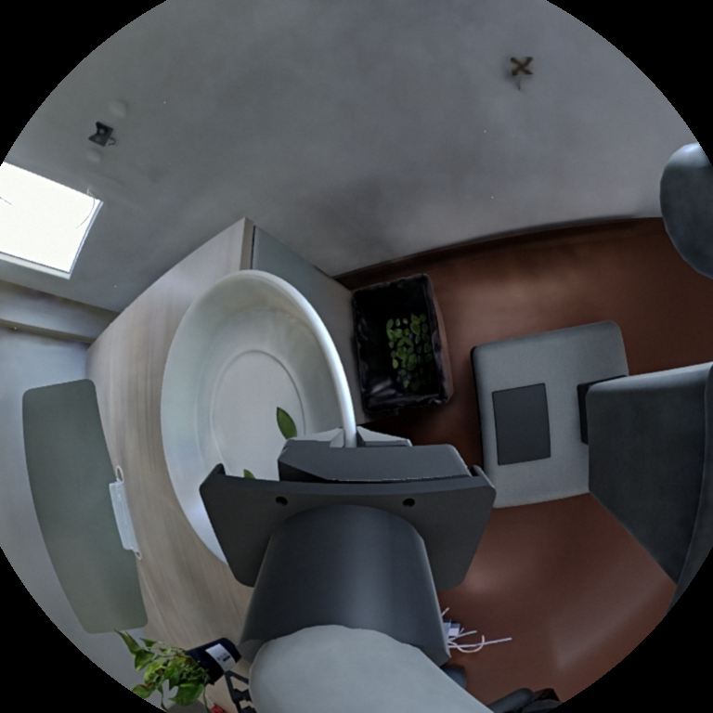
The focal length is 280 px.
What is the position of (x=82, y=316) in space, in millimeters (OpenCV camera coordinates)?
(-1225, -180, 802)

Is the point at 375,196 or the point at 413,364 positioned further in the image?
the point at 413,364

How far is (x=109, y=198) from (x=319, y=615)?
0.810m

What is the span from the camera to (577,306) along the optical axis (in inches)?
28.72

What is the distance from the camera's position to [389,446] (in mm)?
105

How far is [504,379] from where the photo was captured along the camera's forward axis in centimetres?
65.6

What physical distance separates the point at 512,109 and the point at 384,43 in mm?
272

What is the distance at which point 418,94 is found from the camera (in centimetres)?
31.9

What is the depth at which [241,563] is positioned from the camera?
0.086 m

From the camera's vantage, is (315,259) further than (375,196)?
Yes

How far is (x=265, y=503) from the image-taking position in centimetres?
7.8

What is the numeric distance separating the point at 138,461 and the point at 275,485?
2.140 ft

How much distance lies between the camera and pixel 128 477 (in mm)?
507

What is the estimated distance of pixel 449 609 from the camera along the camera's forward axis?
0.743 meters

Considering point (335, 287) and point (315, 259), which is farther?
point (315, 259)

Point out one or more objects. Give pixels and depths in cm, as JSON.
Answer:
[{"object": "desk divider panel", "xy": [74, 480], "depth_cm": 40.3}, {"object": "green plant", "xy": [227, 643], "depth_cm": 29.8}, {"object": "black trash bin", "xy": [389, 385], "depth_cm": 79.0}]

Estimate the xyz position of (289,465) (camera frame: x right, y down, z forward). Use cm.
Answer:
(-2.4, 4.0, 9.4)

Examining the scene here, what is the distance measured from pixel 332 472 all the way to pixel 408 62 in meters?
0.537
